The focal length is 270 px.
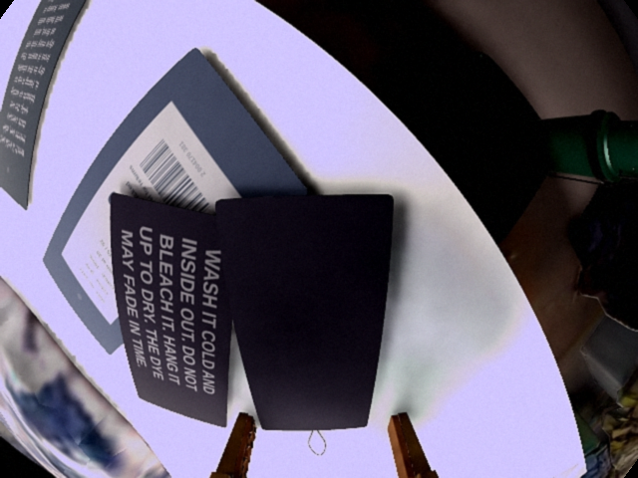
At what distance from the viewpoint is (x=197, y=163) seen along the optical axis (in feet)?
0.226

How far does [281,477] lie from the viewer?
0.120m

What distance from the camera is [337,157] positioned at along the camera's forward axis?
7.2 centimetres

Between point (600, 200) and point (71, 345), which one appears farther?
point (600, 200)

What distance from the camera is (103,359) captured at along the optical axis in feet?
0.316

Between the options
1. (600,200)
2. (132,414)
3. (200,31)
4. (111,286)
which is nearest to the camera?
(200,31)

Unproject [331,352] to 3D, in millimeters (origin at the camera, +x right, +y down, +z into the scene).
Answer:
(4, 38, 84)

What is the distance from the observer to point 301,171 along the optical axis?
7.3cm

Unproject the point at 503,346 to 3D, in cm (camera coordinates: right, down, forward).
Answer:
(8.0, 4.6, 9.0)

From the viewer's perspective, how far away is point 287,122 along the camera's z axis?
0.069 meters

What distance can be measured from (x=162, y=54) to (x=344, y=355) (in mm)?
118

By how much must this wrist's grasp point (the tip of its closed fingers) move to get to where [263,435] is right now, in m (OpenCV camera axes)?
(-0.029, 0.012, 0.004)

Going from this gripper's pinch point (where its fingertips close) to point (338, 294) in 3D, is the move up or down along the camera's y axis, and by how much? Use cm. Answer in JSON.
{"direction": "up", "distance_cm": 6.9}

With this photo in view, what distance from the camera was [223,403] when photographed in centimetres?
9.4

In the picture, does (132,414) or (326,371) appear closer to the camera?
(326,371)

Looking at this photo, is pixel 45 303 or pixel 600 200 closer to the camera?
pixel 45 303

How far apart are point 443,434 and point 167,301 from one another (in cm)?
14.9

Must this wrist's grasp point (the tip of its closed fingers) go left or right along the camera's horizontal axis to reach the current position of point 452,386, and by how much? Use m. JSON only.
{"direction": "right", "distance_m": 0.057}

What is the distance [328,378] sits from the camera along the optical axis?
0.289 ft

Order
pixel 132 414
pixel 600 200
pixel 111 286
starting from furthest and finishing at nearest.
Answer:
pixel 600 200 > pixel 132 414 > pixel 111 286

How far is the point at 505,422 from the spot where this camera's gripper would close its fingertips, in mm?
118

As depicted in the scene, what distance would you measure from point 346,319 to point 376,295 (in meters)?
0.012

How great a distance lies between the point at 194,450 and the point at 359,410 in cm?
11.1

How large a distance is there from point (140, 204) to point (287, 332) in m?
0.061

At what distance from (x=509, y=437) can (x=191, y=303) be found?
0.703 ft

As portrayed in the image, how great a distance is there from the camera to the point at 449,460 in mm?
118

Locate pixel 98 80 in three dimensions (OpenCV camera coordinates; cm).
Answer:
(-8.2, -5.9, 6.2)
